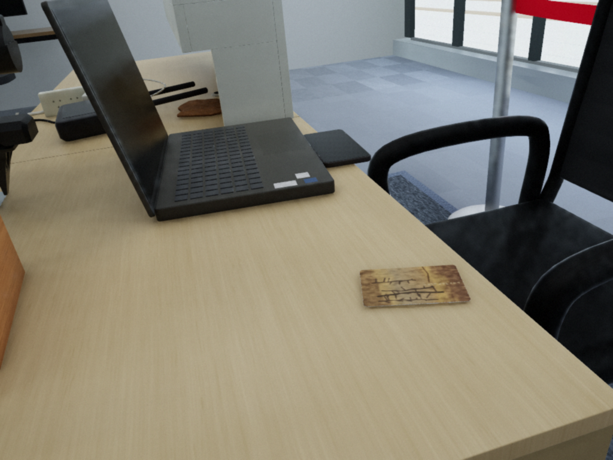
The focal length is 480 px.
### Relative to the camera, is the spot at (200, 124) nearer than the brown card at (438, 278)?
nope

### Compared with the spot at (100, 333), is the flat brown scrap at (214, 108) closer to the camera?
nope

### Range to the spot at (170, 229)? Report lengths in centimetres. No need to be exact.
about 55 cm

### What depth would a depth sensor at the camera report for the spot at (192, 238)? Report lengths in centimetres. No need to be exact.
about 53 cm

### For this image, determine the depth of the spot at (556, 420). Report lengths in centimetres. No need to be exact.
about 28 cm

### Checking: how far is the spot at (54, 317) from my camera right now? Report lengths in centimetres. No need to be exact.
about 42 cm

